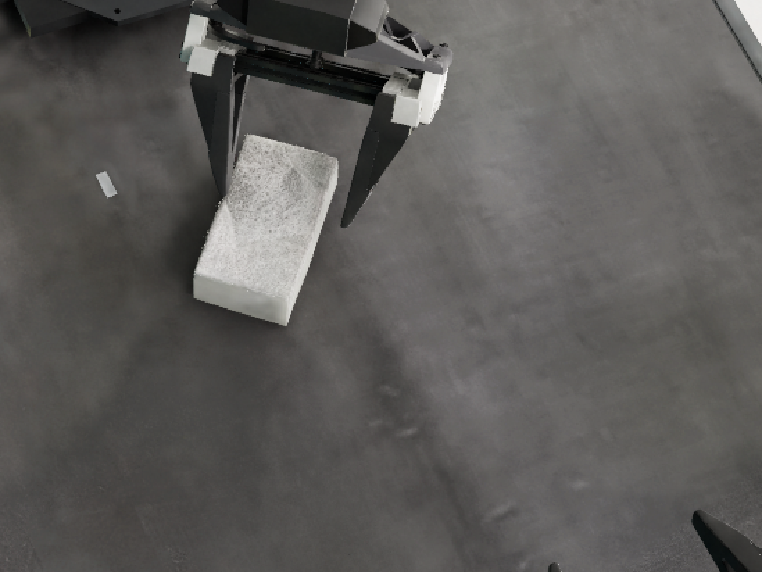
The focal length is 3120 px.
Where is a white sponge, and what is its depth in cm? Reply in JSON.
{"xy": [285, 233], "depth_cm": 181.3}
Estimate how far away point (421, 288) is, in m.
1.828
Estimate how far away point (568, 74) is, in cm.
190.8
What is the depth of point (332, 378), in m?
1.796
